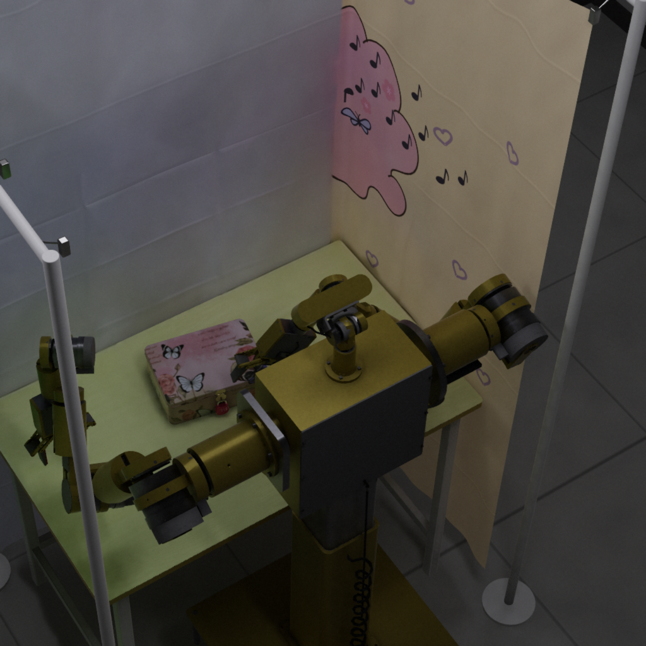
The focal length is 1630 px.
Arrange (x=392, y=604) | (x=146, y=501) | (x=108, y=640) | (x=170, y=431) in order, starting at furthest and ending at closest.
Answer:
(x=392, y=604) > (x=170, y=431) > (x=108, y=640) > (x=146, y=501)

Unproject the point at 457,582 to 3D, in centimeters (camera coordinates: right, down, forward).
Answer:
(35.5, 68.4, 428.5)

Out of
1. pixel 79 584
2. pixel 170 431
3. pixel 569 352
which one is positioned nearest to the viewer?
pixel 569 352

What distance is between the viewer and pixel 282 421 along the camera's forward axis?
303.5cm

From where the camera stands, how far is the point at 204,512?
9.866ft

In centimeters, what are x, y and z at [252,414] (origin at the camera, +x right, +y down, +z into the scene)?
(-13.1, 17.0, 303.6)

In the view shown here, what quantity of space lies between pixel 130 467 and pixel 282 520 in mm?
1482

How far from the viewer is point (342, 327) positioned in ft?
9.704

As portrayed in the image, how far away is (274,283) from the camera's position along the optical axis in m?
3.957

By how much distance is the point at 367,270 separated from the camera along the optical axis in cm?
399.2

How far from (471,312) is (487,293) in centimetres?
6.2

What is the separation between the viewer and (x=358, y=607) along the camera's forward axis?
12.009 ft

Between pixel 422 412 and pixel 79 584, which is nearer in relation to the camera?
pixel 422 412

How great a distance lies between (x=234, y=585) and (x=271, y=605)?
10.7 centimetres

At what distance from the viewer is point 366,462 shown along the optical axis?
3.191 m

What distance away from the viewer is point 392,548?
434.7 cm

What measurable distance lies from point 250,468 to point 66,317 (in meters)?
0.716

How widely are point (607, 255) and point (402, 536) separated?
4.065 feet

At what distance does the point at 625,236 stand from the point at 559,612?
4.557 ft

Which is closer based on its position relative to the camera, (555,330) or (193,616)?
(193,616)

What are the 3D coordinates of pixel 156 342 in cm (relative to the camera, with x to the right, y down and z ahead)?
(-39.3, 4.5, 382.9)

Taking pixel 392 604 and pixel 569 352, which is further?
pixel 392 604

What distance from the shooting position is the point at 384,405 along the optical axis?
10.094 feet
